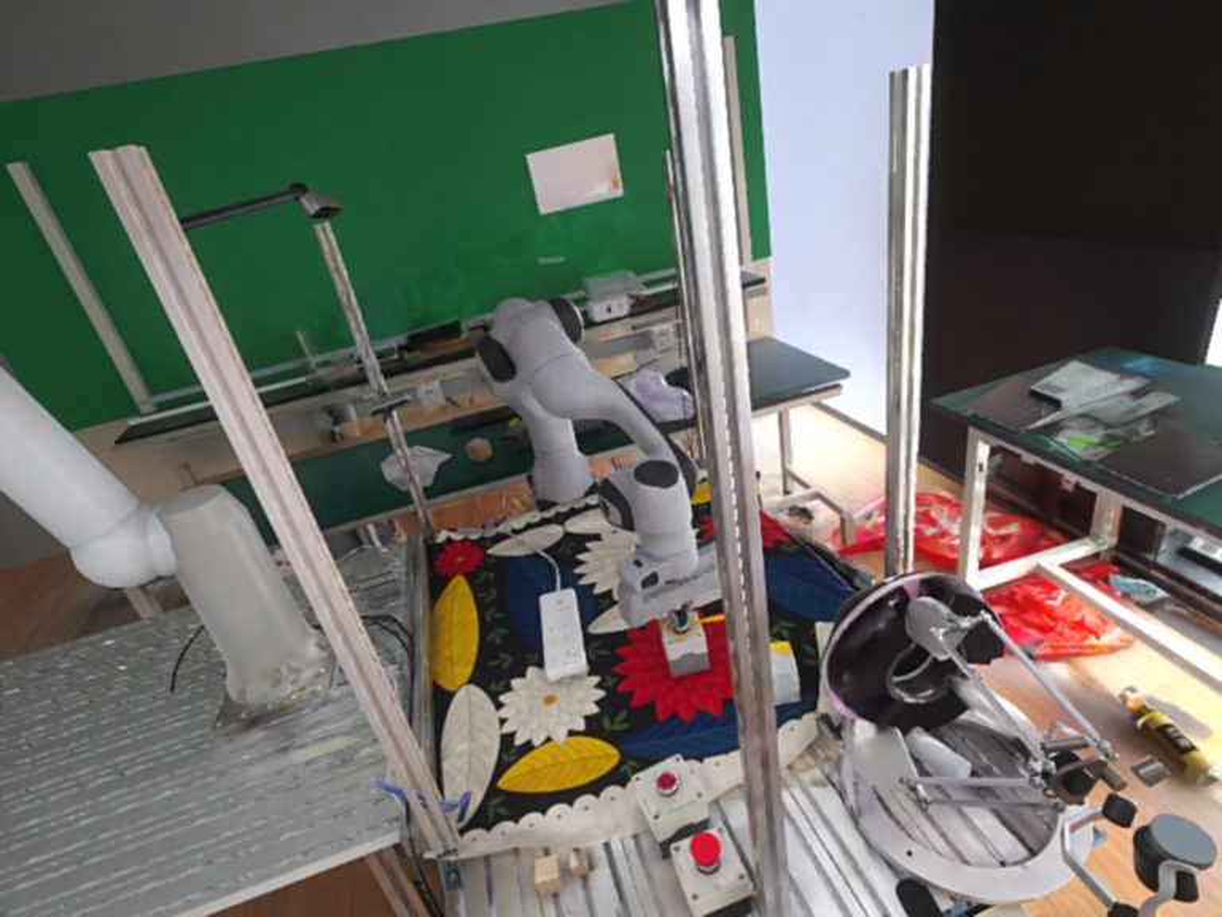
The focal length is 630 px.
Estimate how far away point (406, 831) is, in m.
0.850
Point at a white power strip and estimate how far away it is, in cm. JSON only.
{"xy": [552, 615], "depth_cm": 126.1}
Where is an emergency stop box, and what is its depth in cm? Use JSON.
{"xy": [705, 876], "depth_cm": 73.6}
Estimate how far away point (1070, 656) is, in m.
1.871
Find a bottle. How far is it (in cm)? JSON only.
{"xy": [1186, 752], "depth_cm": 150.8}
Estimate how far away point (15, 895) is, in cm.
87.2
